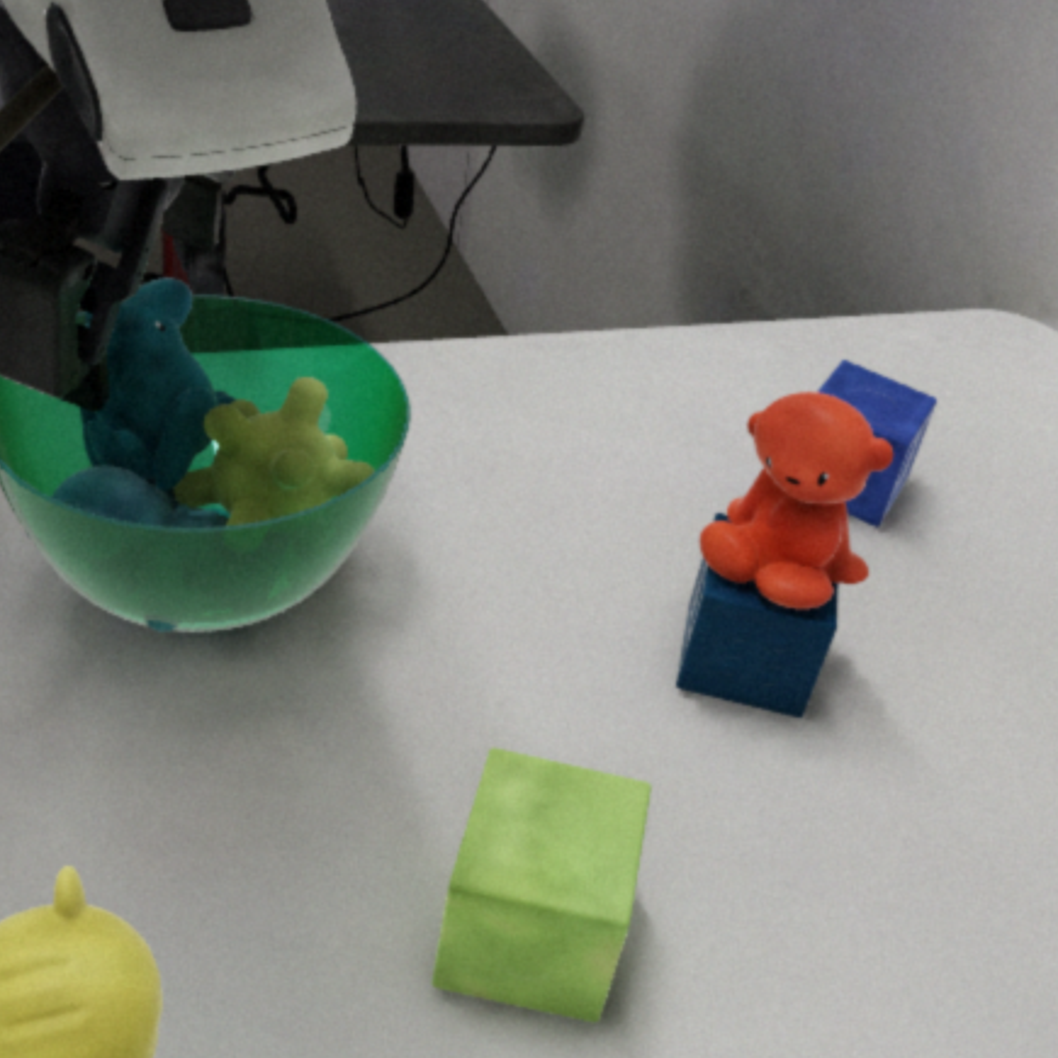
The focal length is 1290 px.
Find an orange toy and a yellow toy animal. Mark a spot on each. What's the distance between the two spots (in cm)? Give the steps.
Orange toy: pixel (791, 509), depth ~ 49.8 cm
Yellow toy animal: pixel (86, 1054), depth ~ 24.4 cm
Difference in the image plane ~ 17.8 cm
Depth difference = 49.8 - 24.4 = 25.4 cm
Distance = sqrt(difference in the image plane**2 + depth difference**2) = sqrt(17.8**2 + 25.4**2) = 31.0 cm
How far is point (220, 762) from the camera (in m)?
0.454
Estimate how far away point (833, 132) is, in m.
1.100
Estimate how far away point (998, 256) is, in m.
0.928
